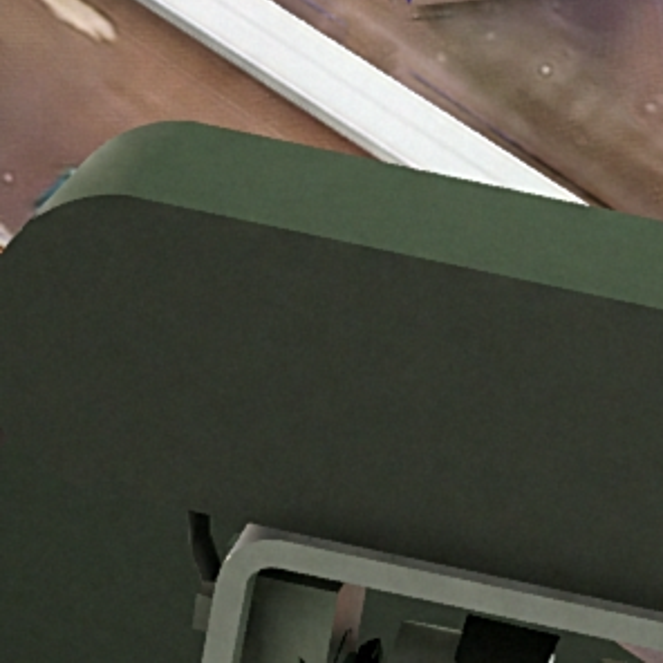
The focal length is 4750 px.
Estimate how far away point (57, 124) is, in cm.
137.7
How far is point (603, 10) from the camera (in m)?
1.393
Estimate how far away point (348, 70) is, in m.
1.371
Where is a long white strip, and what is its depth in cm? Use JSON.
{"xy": [419, 124], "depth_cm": 136.2}
